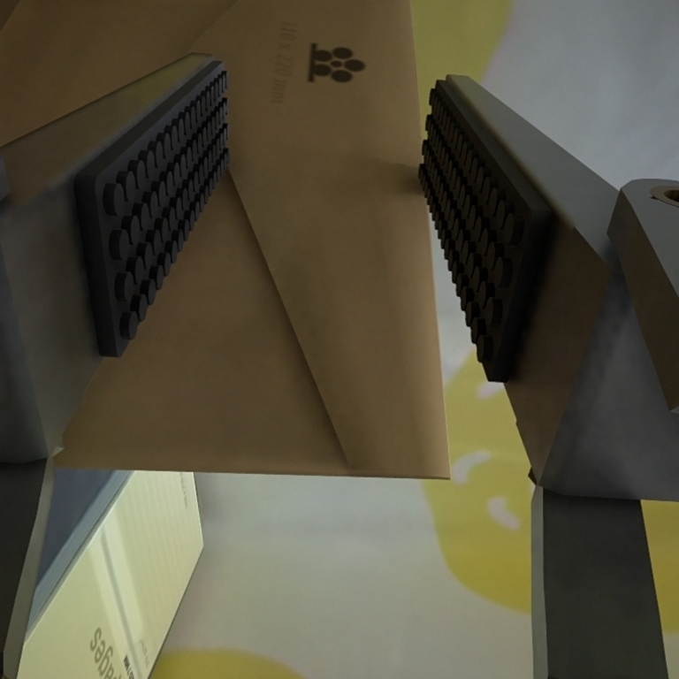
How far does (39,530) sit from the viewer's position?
52 mm

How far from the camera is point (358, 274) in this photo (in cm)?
11.2

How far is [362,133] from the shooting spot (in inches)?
5.36

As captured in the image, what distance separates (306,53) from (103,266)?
0.113 metres

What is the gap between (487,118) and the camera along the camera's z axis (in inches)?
3.45

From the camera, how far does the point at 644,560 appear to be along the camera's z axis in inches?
2.04

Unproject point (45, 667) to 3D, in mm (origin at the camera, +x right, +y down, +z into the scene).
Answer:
(-125, 139, 263)

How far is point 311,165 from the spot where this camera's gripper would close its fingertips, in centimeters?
0.9

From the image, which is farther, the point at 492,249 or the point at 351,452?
the point at 351,452

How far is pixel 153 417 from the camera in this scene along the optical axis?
9.7cm

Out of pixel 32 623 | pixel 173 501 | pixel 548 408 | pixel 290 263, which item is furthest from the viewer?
pixel 173 501

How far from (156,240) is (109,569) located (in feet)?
0.941

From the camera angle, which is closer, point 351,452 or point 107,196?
point 107,196

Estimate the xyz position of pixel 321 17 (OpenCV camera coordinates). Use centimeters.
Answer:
(-0.5, -8.5, 16.3)

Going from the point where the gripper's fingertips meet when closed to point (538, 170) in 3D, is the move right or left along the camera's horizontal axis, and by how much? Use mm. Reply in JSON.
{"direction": "right", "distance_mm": 24}

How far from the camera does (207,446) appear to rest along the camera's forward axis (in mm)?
94

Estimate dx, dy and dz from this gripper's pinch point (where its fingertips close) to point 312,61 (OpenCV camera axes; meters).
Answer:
(-0.004, -0.025, 0.027)

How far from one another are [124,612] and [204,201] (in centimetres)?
30.2

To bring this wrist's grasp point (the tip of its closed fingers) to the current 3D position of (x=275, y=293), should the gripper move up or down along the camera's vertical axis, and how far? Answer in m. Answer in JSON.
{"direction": "down", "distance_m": 0.035}

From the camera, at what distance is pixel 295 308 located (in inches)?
4.19

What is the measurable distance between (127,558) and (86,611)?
42 millimetres

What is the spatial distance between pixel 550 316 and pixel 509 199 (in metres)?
0.015

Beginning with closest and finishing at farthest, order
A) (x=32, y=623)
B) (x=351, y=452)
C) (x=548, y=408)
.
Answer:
(x=548, y=408) → (x=351, y=452) → (x=32, y=623)

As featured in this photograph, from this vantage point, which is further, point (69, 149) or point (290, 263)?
point (290, 263)

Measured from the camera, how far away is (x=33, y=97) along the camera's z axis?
143 mm

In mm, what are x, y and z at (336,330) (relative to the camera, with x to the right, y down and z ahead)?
(-1, -2, 105)
